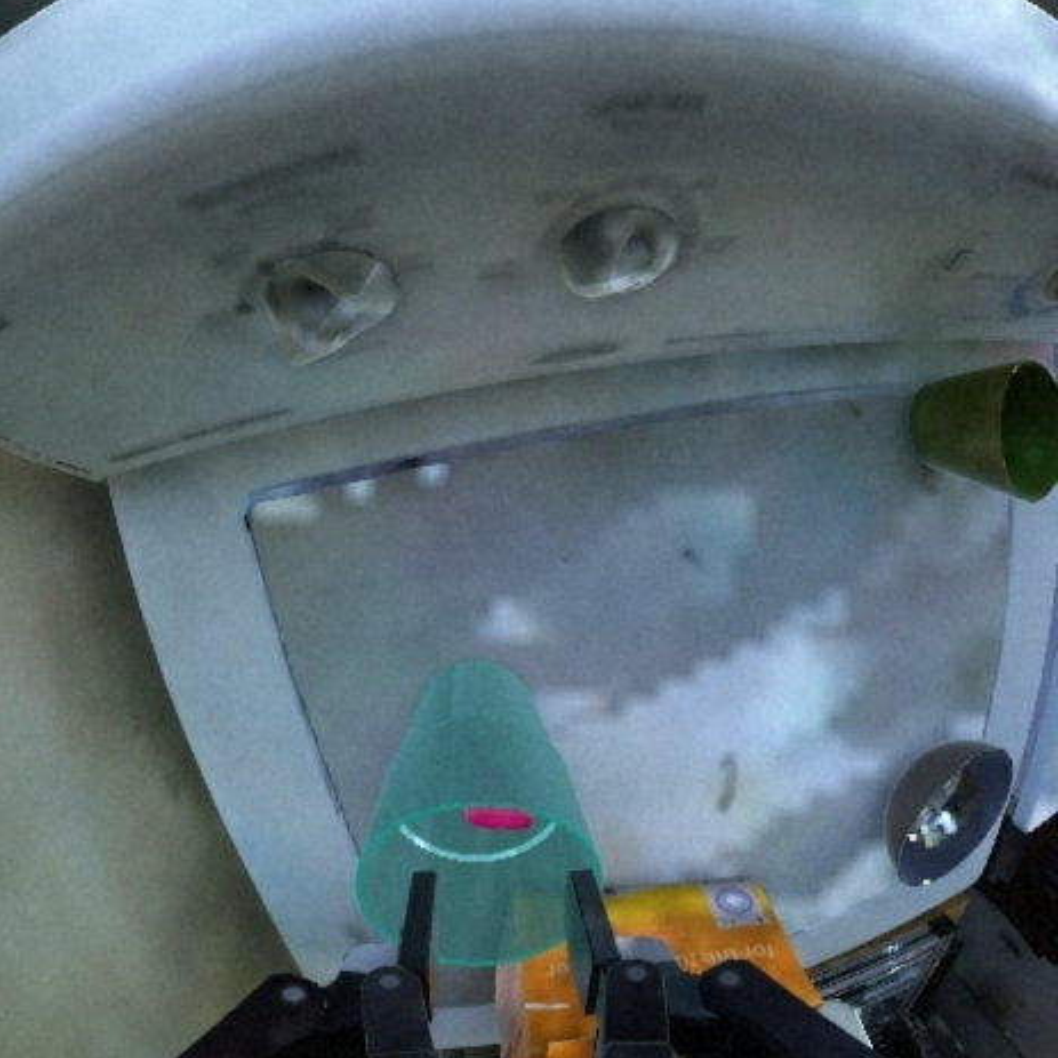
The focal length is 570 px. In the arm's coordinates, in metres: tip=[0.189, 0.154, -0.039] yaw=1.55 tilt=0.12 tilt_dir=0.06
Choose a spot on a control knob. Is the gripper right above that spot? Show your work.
Control knob: pixel (634, 257)
Going straight down, the gripper lands at: (497, 813)
Offset right in the picture ~ 0.041 m
Offset up in the picture ~ 0.175 m
Picture right, in the arm's axes = (cos(yaw), sin(yaw)) = (cos(1.55), sin(1.55)) = (0.021, 1.000)
Picture up, in the arm's axes = (-sin(yaw), cos(yaw)) = (-1.000, 0.021)
Move = offset right * picture right + offset up * picture up = 0.041 * (0.021, 1.000) + 0.175 * (-1.000, 0.021) = (-0.174, 0.045) m
Goal = tip + move = (0.189, 0.154) + (-0.174, 0.045) = (0.015, 0.199) m
Length of the move = sqrt((-0.174)**2 + 0.045**2) = 0.180 m
Lined up (within 0.02 m)? 0.180 >= 0.02, so no
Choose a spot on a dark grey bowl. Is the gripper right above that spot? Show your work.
Dark grey bowl: pixel (960, 821)
Going straight down, the gripper lands at: (497, 813)
Offset right in the picture ~ 0.385 m
Offset up in the picture ~ -0.157 m
Picture right, in the arm's axes = (cos(yaw), sin(yaw)) = (cos(1.55), sin(1.55)) = (0.021, 1.000)
Picture up, in the arm's axes = (-sin(yaw), cos(yaw)) = (-1.000, 0.021)
Move = offset right * picture right + offset up * picture up = 0.385 * (0.021, 1.000) + (-0.157) * (-1.000, 0.021) = (0.165, 0.382) m
Goal = tip + move = (0.189, 0.154) + (0.165, 0.382) = (0.354, 0.536) m
Length of the move = sqrt(0.165**2 + 0.382**2) = 0.416 m
Lined up (within 0.02 m)? 0.416 >= 0.02, so no
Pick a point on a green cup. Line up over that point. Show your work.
Green cup: pixel (1018, 423)
Going straight down, the gripper lands at: (497, 813)
Offset right in the picture ~ 0.321 m
Offset up in the picture ~ 0.147 m
Picture right, in the arm's axes = (cos(yaw), sin(yaw)) = (cos(1.55), sin(1.55)) = (0.021, 1.000)
Picture up, in the arm's axes = (-sin(yaw), cos(yaw)) = (-1.000, 0.021)
Move = offset right * picture right + offset up * picture up = 0.321 * (0.021, 1.000) + 0.147 * (-1.000, 0.021) = (-0.140, 0.324) m
Goal = tip + move = (0.189, 0.154) + (-0.140, 0.324) = (0.049, 0.478) m
Length of the move = sqrt((-0.140)**2 + 0.324**2) = 0.353 m
Lined up before the move (within 0.02 m)? 0.353 >= 0.02, so no
